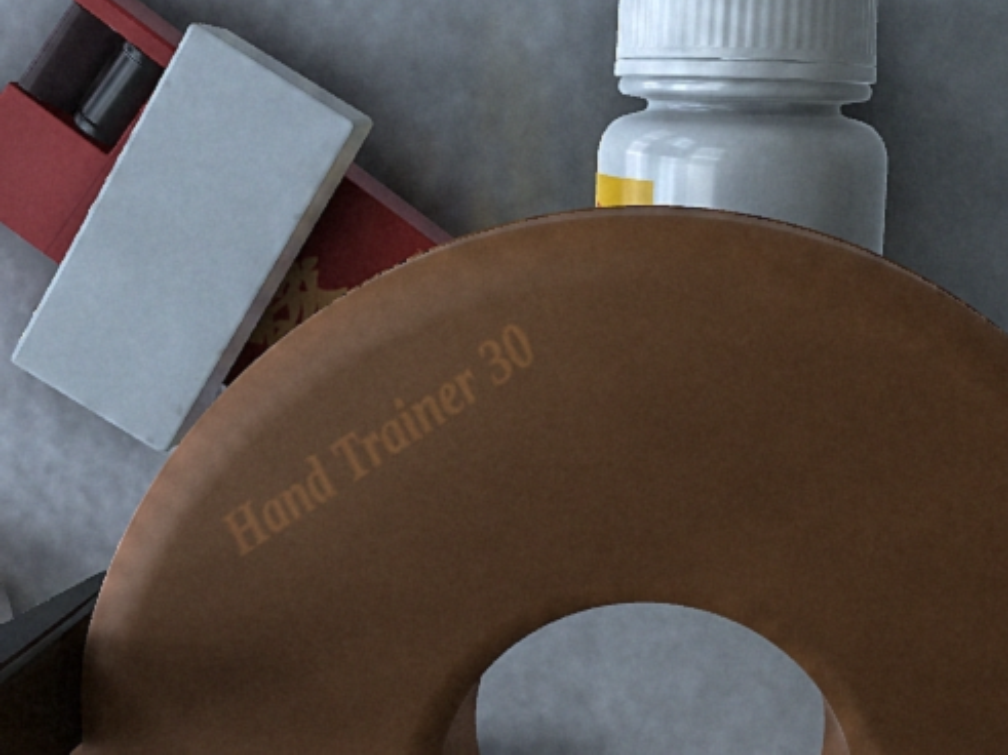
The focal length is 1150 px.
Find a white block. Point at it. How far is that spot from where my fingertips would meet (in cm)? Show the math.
Where the fingertips would meet: pixel (651, 659), depth ≈ 9.7 cm
White block: pixel (130, 360), depth ≈ 14.7 cm
Forward = object depth - fingertip depth = 14.7 - 9.7 = 5.0 cm
Right of the fingertips ≈ -6.7 cm
Down from the fingertips ≈ -2.1 cm
Total distance = √(forward² + right² + down²) = √(5.0² + (-6.7)² + (-2.1)²) = 8.6 cm
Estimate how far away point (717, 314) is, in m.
0.080
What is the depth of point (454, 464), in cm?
8.1
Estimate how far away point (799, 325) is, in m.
0.080
